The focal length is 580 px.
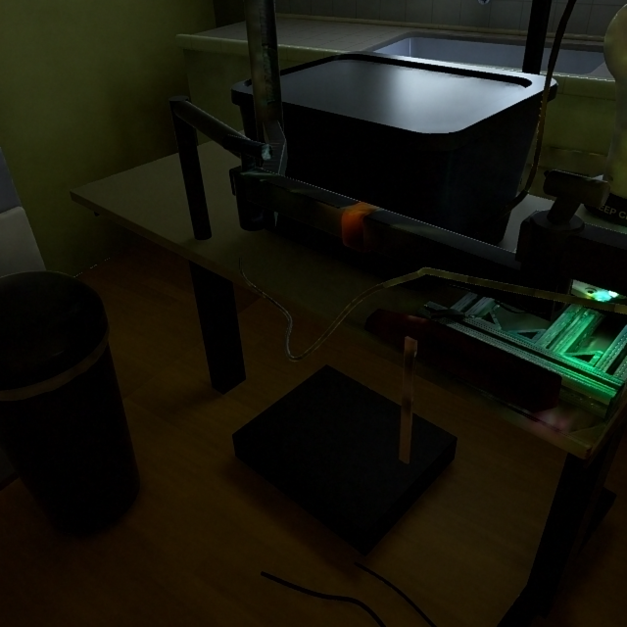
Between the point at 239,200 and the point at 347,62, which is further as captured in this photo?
the point at 347,62

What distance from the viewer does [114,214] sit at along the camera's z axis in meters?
1.25

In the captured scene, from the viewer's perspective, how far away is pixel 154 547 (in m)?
1.45

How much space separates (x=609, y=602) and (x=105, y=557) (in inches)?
46.32

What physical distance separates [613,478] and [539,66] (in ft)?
3.54

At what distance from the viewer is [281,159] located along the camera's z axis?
1.898 feet

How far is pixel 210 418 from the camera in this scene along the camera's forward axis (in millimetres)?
1802

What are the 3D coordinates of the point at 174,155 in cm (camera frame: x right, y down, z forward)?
(-36.3, -41.4, 152.5)

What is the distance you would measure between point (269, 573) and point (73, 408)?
597 millimetres

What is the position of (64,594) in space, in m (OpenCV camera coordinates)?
(-0.582, 0.656, 1.362)

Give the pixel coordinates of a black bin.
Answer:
(58, 316)

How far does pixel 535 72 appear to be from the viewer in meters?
1.12

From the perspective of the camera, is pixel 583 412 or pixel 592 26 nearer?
pixel 583 412

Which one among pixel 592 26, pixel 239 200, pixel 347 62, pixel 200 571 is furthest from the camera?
pixel 592 26

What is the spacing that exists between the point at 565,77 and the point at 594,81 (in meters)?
0.07

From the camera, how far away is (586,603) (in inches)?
50.75

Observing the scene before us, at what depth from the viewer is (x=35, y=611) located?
1331 millimetres

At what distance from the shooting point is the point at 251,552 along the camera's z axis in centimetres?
142.8
